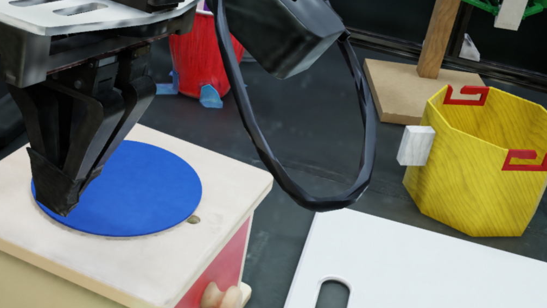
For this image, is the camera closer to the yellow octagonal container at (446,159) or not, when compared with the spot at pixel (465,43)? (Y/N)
Y

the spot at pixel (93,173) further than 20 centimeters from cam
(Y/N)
Y

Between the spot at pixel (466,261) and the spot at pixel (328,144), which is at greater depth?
The spot at pixel (328,144)

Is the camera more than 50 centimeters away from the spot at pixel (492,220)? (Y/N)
Y

